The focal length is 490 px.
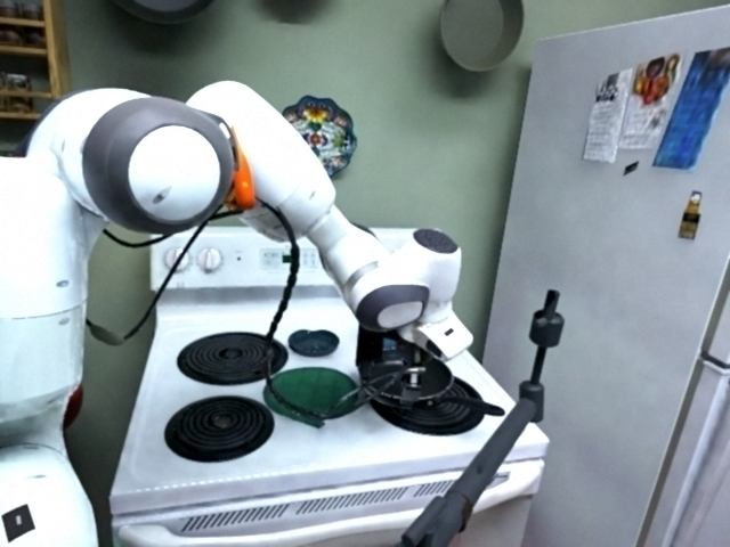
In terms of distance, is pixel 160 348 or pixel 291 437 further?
pixel 160 348

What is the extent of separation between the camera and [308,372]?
107.5 centimetres

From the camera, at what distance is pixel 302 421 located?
921 millimetres

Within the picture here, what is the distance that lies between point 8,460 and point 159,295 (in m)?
0.184

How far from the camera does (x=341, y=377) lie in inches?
41.83

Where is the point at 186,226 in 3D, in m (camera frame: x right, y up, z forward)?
(-0.140, 0.037, 0.382)

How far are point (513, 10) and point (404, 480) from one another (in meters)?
1.152

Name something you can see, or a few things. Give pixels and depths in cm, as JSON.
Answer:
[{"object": "coil stove burner", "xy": [432, 411], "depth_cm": 96.9}]

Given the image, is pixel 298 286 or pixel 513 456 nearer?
pixel 513 456

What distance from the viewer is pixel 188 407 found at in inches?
36.61

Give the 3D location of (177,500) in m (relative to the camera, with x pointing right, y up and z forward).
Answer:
(-0.289, -0.351, 0.754)

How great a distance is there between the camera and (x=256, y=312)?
131.2 cm

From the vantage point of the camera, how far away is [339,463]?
2.689 feet

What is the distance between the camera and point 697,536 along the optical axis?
37.64 inches

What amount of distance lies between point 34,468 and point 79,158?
0.262 metres

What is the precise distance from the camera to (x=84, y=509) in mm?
406

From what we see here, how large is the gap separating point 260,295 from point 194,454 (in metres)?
0.545
